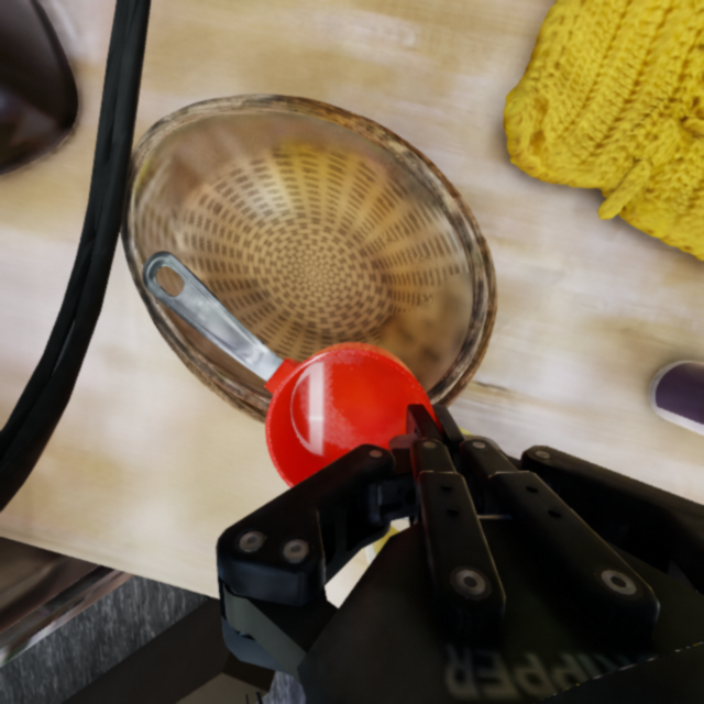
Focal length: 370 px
The photo places pixel column 362, row 424 at a depth of 0.189 meters.
The camera is separated from pixel column 185, row 440 by 0.317 meters.
Judging by eye, the red measuring cup at column 355, row 395 is 0.187 meters from the camera.
Comparing pixel column 210, row 449 and pixel column 309, row 504, the smaller distance from the camera belongs to pixel column 309, row 504.
Given pixel column 563, row 362 and pixel column 59, row 551, the farther one from the lens is pixel column 59, row 551.
Pixel column 112, row 336 is at a depth of 0.309 meters.
